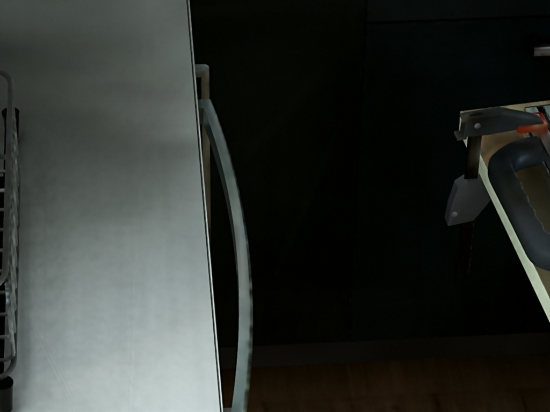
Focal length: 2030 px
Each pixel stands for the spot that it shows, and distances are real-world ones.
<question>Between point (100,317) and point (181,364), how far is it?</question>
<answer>0.11 meters</answer>
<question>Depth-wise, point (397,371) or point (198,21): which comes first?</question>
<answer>point (198,21)</answer>
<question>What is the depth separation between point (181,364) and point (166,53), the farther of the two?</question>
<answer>0.40 meters</answer>
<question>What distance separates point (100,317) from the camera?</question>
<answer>2.03 meters</answer>
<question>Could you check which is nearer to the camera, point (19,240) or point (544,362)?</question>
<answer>point (19,240)</answer>
